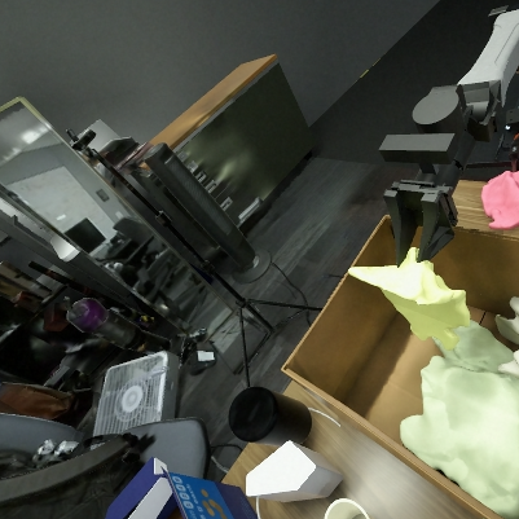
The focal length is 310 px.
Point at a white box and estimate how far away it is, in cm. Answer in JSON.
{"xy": [295, 475], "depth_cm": 51.6}
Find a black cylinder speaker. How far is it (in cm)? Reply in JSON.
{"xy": [289, 419], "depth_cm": 59.8}
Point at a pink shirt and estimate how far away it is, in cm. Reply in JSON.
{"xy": [500, 199], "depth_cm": 80.8}
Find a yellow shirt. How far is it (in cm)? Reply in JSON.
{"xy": [449, 313], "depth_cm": 48.4}
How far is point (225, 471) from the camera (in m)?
1.400
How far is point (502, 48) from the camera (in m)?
0.484
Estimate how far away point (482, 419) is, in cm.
48.9
